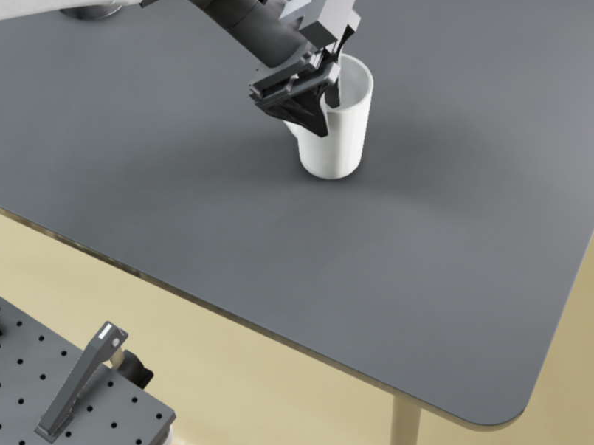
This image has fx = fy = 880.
Q1. How far is the point at (99,152) from me, looking through this camera (inches)?
A1. 40.3 inches

Q2. How far is the point at (494,398) from me, looking through this camera (inches)?
A2. 33.4 inches

Q3. How far is the point at (444,336) from me, looking through this camera (inches)?
A3. 34.9 inches

Q4. How far is the point at (117,425) from me, looking through this camera (inches)?
A4. 33.1 inches

